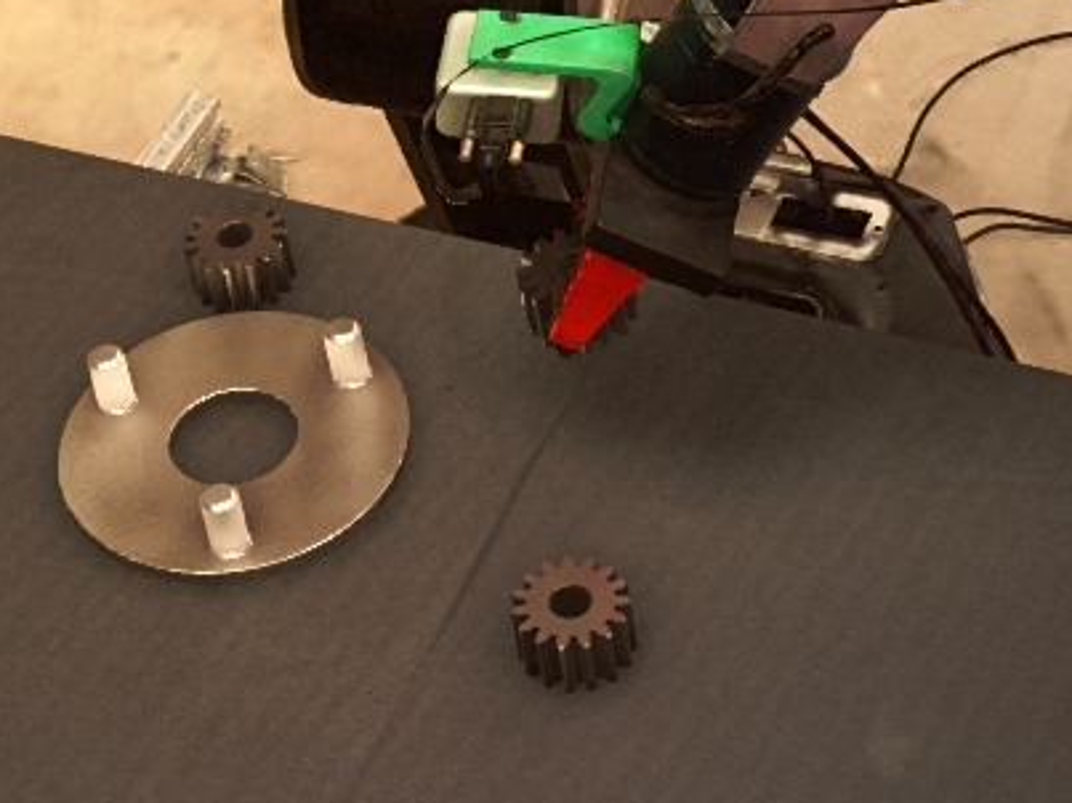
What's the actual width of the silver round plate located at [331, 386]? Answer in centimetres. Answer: about 14 centimetres
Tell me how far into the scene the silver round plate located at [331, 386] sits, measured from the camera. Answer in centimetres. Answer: about 124 centimetres
